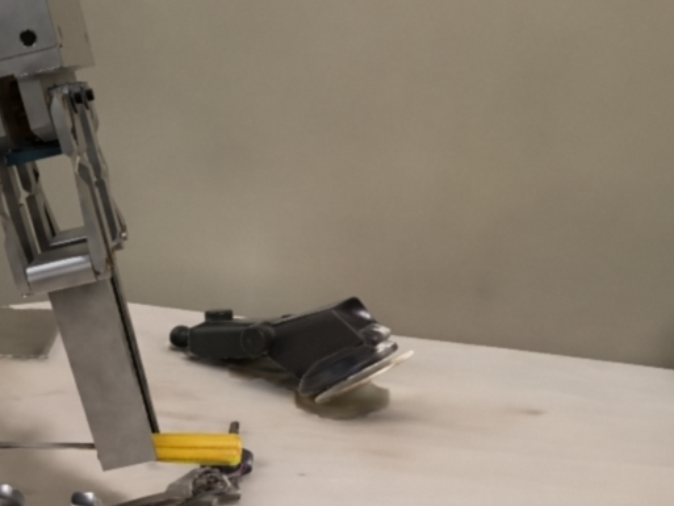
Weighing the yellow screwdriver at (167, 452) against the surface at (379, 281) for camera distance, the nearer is the yellow screwdriver at (167, 452).
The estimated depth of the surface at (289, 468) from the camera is 17 in.
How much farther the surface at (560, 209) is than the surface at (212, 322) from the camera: 5 in.
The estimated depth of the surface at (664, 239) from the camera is 26 in.
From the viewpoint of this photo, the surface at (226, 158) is 27 in away.
